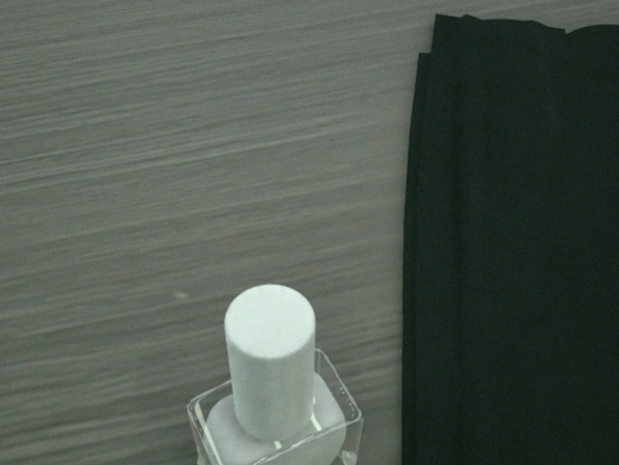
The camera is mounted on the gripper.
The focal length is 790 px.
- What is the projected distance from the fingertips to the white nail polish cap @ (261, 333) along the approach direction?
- Approximately 3.4 cm
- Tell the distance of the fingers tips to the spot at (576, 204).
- Approximately 16.3 cm
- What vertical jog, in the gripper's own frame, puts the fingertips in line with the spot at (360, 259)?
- Down: 3.6 cm
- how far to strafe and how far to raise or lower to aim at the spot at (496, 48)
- Right: 7.5 cm and up: 0.5 cm
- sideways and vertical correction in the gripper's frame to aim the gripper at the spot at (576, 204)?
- Right: 8.7 cm and down: 2.6 cm
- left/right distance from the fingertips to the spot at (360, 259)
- Right: 2.2 cm
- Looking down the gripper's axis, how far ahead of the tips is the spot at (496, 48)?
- Approximately 20.3 cm
